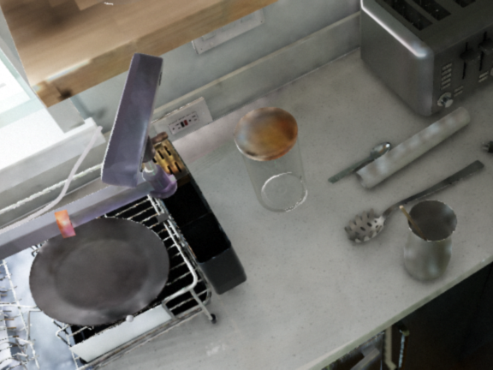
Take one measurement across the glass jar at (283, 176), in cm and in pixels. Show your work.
Actual span ≈ 10.6 cm
Edge pixels: (252, 185), (303, 171)
Apparent span = sqrt((303 - 252)^2 + (185 - 171)^2) = 53 px
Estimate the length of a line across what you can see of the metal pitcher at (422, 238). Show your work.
Actual span ≈ 7.8 cm
Edge pixels: (406, 236), (451, 243)
Apparent span = sqrt((451 - 406)^2 + (243 - 236)^2) = 46 px
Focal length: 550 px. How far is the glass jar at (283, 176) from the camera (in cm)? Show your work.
Depth = focal length * actual span / apparent span = 550 * 10.6 / 53 = 110.0 cm
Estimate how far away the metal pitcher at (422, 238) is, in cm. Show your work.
Depth = focal length * actual span / apparent span = 550 * 7.8 / 46 = 93.3 cm
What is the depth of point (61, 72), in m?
0.670
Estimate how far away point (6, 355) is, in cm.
97.2
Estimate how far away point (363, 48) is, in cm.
131.4
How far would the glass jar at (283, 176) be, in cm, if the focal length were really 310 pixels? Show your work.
Depth = focal length * actual span / apparent span = 310 * 10.6 / 53 = 62.0 cm
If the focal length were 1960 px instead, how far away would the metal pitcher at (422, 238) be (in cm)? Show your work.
Depth = focal length * actual span / apparent span = 1960 * 7.8 / 46 = 332.3 cm
